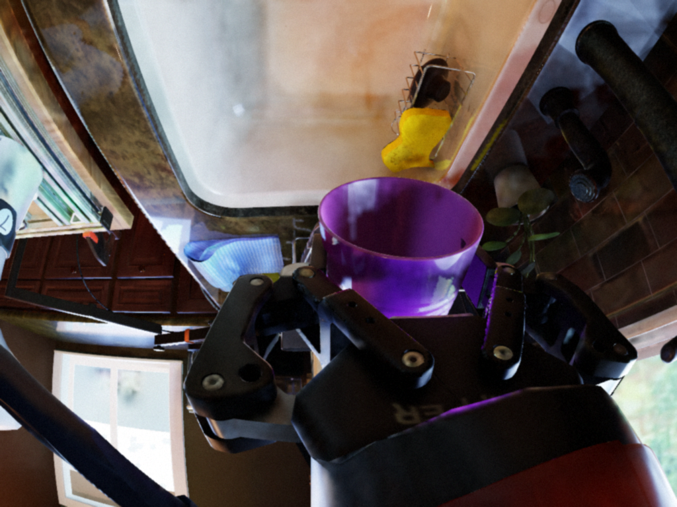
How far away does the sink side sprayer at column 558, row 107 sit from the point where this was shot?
roughly 28.1 cm
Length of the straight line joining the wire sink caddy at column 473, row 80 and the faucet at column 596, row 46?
roughly 17.8 cm
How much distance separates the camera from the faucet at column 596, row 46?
roughly 19.8 cm
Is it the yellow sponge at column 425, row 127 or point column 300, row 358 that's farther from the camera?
point column 300, row 358
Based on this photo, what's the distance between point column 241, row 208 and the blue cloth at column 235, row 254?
roughly 11.7 cm
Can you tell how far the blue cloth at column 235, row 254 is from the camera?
roughly 58.5 cm
